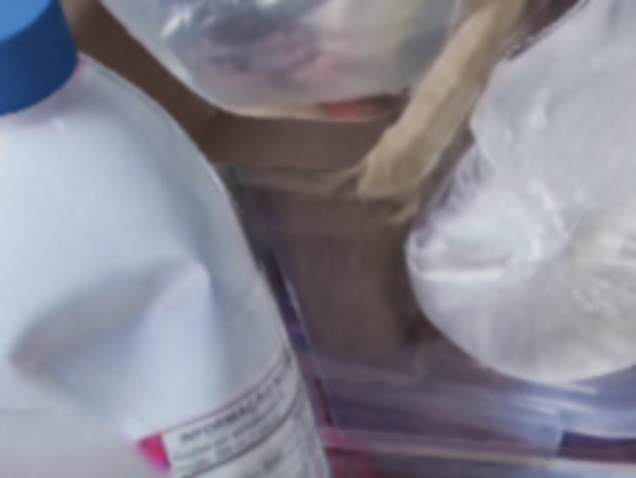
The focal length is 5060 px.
Can you tell how far pixel (459, 337) is from the camera? 1193mm
how far away is pixel (190, 38) from pixel (4, 462) 124mm
What's the 3D distance pixel (459, 337) to pixel (306, 397)? 39mm
Distance of pixel (306, 397) from the lens? 1198mm
What's the camera depth reading for pixel (7, 86)? 1124mm
In this picture, how far from the camera is pixel (190, 38)? 1223mm
What's the distance from my viewpoint to pixel (252, 284)? 1164mm
